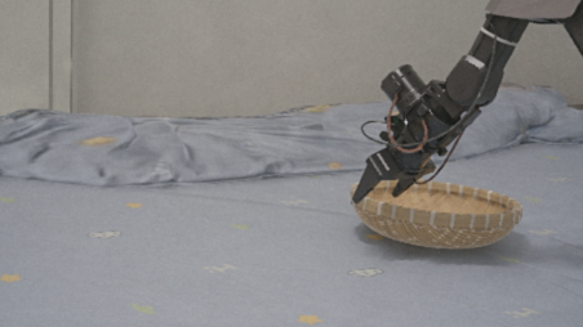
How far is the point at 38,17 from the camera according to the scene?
2.640 meters

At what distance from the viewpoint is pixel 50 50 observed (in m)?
2.675

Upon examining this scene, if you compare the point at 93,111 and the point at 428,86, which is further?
the point at 93,111

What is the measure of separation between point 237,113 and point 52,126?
1144 mm

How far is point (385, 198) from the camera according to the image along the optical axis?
2.071 m

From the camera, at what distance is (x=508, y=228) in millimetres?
1896

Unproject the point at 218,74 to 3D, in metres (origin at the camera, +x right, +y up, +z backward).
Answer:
(-0.211, 0.259, -3.422)

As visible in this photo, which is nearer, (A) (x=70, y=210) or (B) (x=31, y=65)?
(A) (x=70, y=210)

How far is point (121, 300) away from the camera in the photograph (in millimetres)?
1617

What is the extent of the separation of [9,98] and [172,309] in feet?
3.969

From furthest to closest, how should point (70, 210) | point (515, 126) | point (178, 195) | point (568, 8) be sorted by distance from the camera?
point (515, 126)
point (178, 195)
point (70, 210)
point (568, 8)

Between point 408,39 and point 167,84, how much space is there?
811 millimetres

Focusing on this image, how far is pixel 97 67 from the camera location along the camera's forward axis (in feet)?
10.657

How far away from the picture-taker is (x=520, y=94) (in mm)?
3063

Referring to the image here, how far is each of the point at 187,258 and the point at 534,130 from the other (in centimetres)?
130.1

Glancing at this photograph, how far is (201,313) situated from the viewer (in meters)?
1.581

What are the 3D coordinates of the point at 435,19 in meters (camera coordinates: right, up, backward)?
(0.452, 0.452, -3.729)
